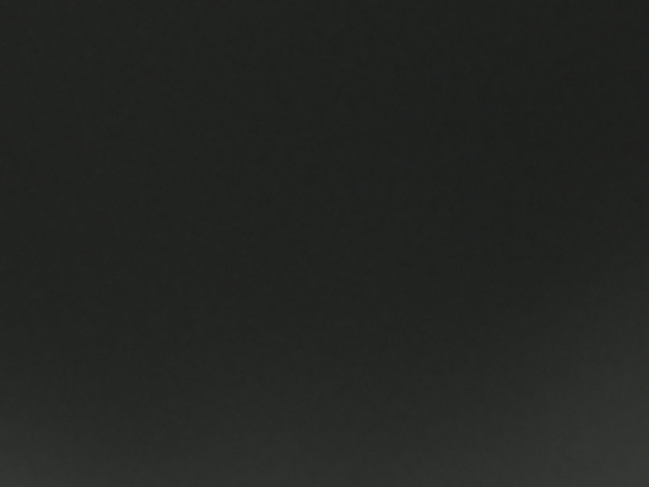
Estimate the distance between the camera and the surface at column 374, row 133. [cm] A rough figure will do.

about 9 centimetres

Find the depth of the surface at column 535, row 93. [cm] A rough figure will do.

about 9 centimetres

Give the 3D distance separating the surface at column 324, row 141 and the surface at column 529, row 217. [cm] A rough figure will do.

about 4 centimetres

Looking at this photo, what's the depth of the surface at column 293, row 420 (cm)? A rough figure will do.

about 15 centimetres

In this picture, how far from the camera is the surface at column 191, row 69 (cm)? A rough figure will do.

about 8 centimetres

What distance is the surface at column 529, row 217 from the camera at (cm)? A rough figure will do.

about 11 centimetres

